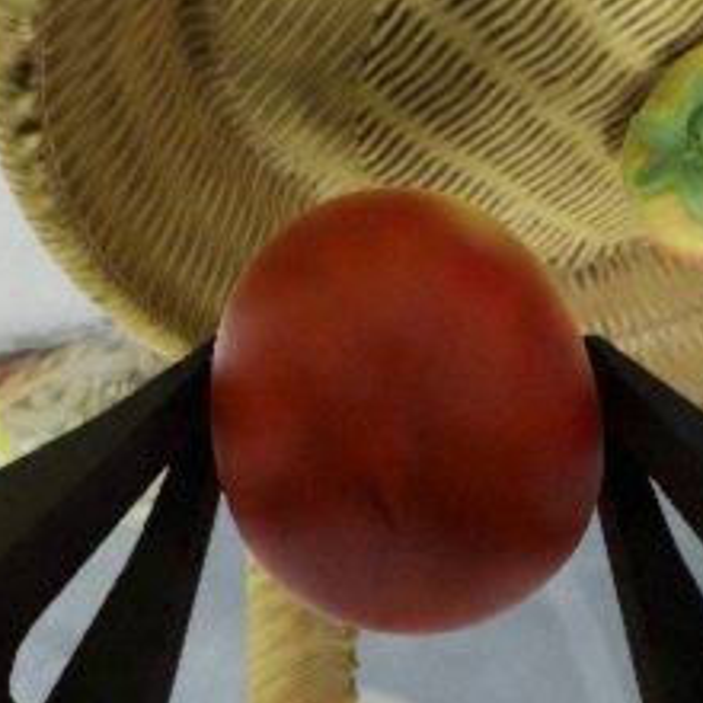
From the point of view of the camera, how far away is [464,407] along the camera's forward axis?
7.8cm

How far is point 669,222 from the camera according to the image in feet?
0.537

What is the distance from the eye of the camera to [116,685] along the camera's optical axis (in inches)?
3.89

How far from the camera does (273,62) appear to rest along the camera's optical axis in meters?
0.165

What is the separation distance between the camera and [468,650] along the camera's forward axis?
38.3 centimetres

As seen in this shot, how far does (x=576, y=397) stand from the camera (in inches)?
3.40

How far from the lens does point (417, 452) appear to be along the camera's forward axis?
0.080 metres

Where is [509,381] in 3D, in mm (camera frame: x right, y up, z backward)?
(21, -2, -79)

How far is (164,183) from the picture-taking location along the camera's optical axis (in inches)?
6.04

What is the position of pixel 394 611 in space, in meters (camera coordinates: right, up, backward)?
(0.008, -0.034, -0.099)

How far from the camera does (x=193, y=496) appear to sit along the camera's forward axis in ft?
0.355

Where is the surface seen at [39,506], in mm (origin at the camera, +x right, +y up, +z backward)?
(-30, -12, -69)
